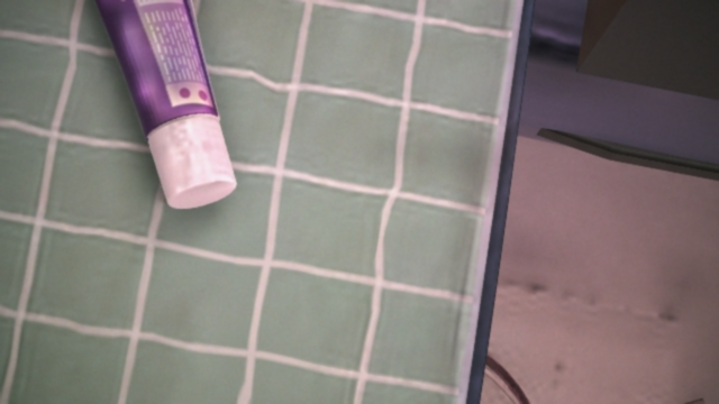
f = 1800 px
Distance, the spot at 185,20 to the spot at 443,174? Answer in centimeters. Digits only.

12.6

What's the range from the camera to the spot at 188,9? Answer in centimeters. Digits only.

75.4

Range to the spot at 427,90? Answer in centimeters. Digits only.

77.3

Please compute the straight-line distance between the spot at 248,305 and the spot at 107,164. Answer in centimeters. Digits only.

8.4

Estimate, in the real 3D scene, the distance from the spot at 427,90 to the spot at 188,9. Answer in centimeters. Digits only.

10.8

